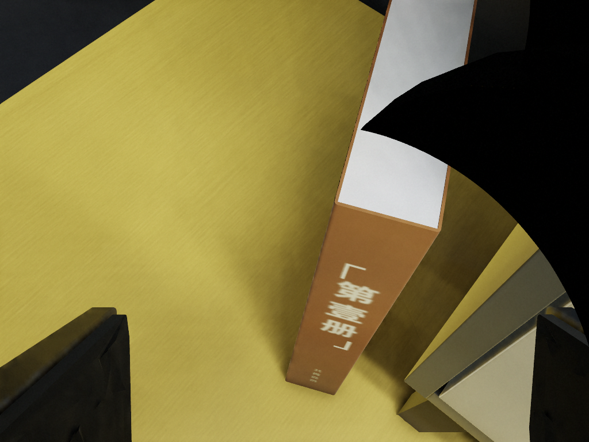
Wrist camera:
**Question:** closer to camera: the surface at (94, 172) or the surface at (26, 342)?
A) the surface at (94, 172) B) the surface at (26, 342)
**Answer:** B

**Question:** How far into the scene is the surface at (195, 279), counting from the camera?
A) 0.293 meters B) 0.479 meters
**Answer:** B

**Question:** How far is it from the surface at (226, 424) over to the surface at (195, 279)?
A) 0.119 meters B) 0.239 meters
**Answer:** A

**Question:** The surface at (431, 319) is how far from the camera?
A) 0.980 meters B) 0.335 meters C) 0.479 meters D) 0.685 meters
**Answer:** C

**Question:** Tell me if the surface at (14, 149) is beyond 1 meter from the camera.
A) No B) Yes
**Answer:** A

